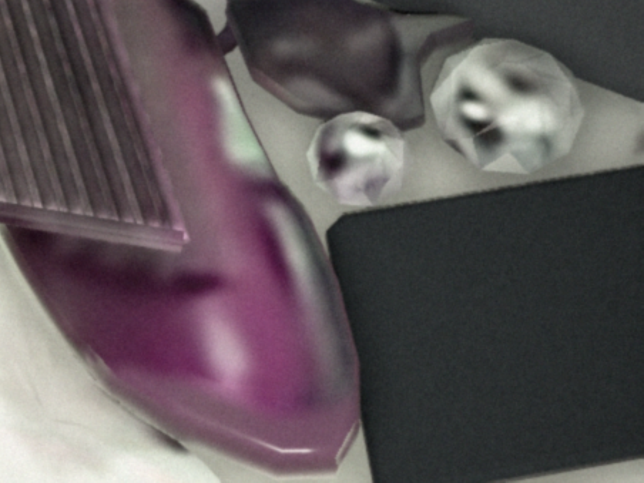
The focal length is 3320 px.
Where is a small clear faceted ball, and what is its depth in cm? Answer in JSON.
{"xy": [344, 165], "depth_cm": 87.5}
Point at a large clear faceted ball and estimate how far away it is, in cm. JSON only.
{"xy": [505, 123], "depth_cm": 88.2}
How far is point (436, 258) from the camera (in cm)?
87.1
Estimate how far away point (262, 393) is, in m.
0.841
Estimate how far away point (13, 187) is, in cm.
85.7
